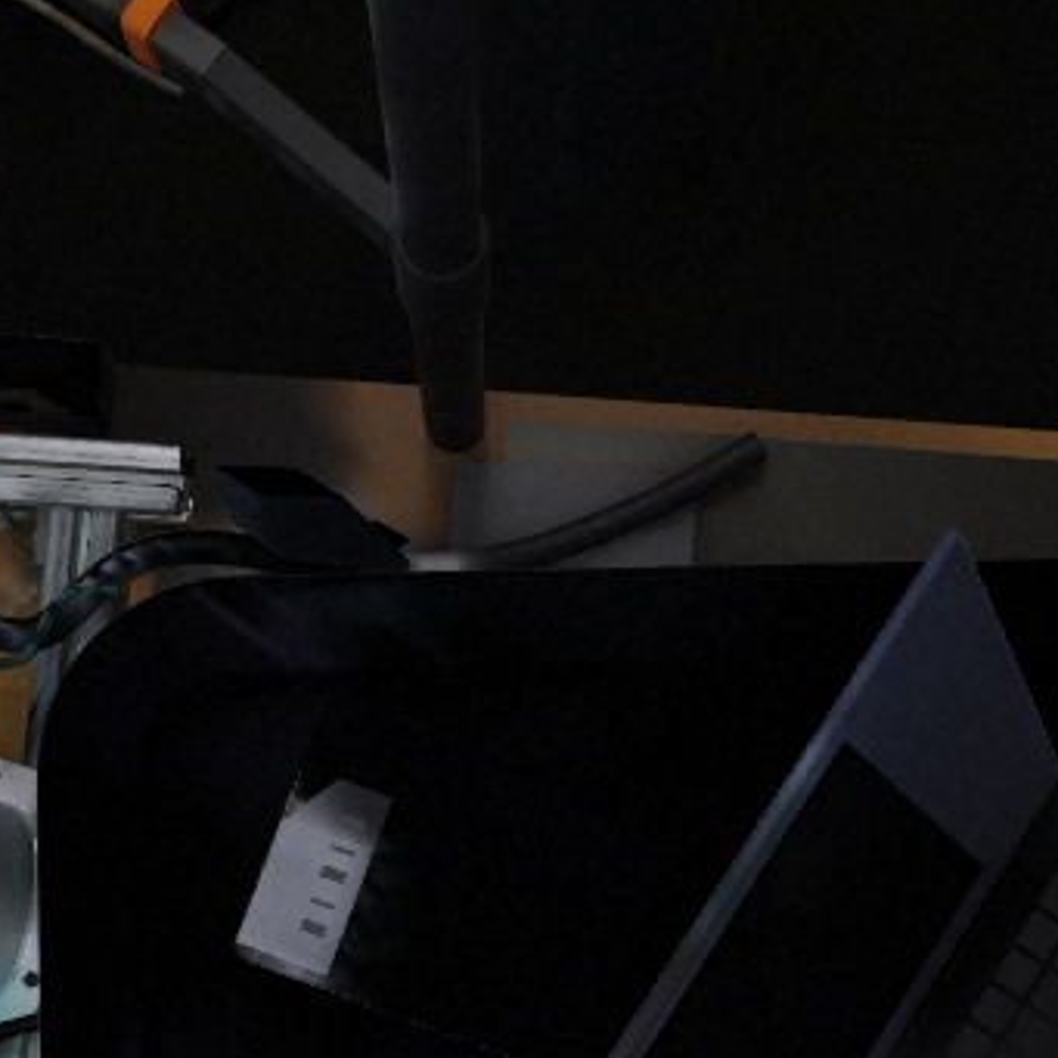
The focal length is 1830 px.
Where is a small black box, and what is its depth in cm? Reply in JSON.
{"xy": [547, 885], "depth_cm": 74.4}
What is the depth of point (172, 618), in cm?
77.8
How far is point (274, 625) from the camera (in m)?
0.779
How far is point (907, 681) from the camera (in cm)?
63.6
